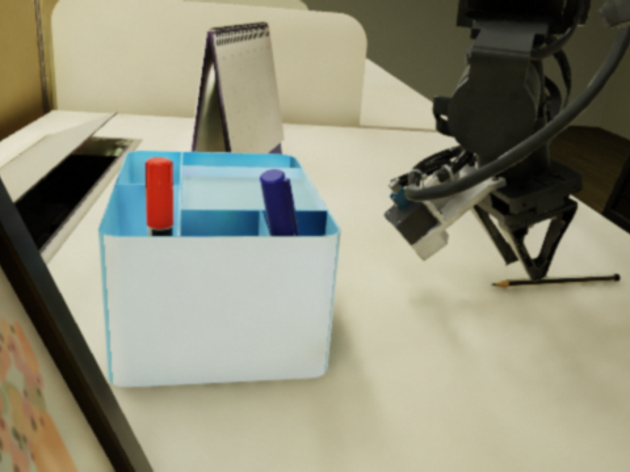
> Which of the desk calendar near (x=222, y=117) and the pencil near (x=509, y=283) is the camera farther from?
desk calendar
> Give the depth of the spot at pixel (x=282, y=231) relative to the camera. [centimeters]
36.8
> How far does the camera sit from the grey cable tray cover near (x=46, y=150) in centimeters?
79.9
